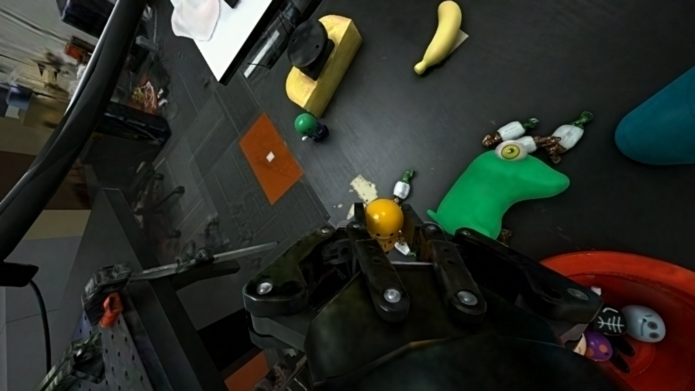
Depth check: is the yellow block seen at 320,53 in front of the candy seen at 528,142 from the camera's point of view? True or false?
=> False
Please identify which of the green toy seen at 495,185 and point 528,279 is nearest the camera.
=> Point 528,279
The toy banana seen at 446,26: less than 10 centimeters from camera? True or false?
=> False
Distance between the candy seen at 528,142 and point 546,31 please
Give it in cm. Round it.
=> 14 centimeters
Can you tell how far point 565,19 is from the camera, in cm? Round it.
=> 24 centimeters
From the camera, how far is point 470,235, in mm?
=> 118 millimeters
